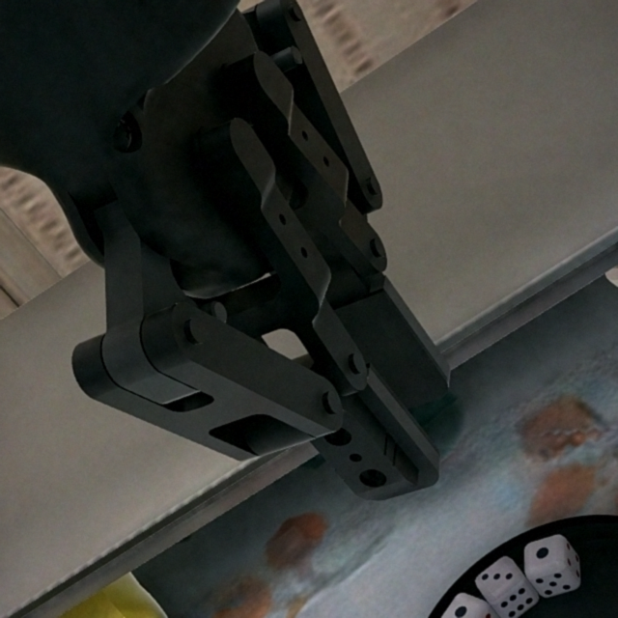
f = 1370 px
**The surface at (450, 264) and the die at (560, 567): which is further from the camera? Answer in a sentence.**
Checking the surface at (450, 264) against the die at (560, 567), the farther from the camera turns out to be the surface at (450, 264).

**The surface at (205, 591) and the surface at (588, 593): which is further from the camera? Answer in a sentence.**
Checking the surface at (205, 591) against the surface at (588, 593), the farther from the camera turns out to be the surface at (205, 591).

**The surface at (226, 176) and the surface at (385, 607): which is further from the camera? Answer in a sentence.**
Checking the surface at (226, 176) against the surface at (385, 607), the farther from the camera turns out to be the surface at (385, 607).

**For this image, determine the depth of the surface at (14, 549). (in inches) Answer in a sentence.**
The surface at (14, 549) lies at roughly 17 inches from the camera.

